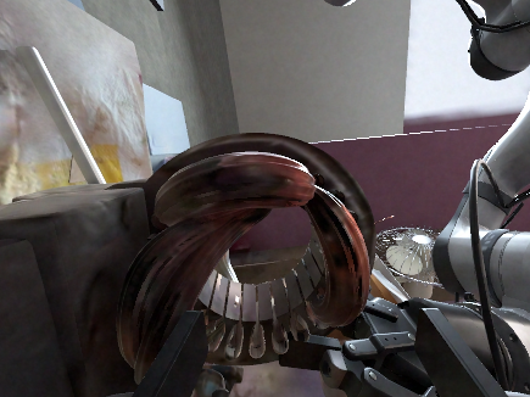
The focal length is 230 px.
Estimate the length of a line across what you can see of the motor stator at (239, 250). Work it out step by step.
Physical size: about 12.7 cm
Endpoints: (129, 268), (375, 228)
Apparent size = sqrt((375 - 129)^2 + (268 - 228)^2) = 249 px
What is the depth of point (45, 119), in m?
0.219
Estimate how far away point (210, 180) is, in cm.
9.3
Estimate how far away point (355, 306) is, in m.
0.120
